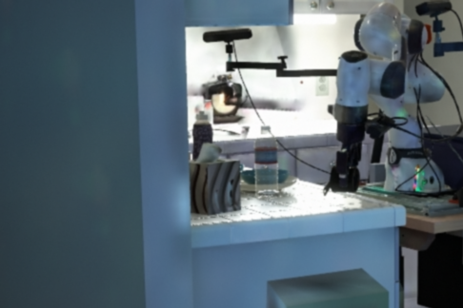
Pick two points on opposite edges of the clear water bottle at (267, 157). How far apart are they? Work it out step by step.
Physical size ≈ 18.5 cm
Opposite edges: (267, 130), (267, 198)
Apparent size = 198 - 130 = 68 px
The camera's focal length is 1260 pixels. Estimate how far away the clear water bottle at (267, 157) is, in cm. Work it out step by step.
Depth = focal length × physical size / apparent size = 1260 × 18.5 / 68 = 342.8 cm
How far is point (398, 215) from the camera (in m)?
3.309
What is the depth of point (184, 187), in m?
2.941
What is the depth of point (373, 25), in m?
3.514
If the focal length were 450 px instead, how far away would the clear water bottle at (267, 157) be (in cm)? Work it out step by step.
Depth = focal length × physical size / apparent size = 450 × 18.5 / 68 = 122.4 cm
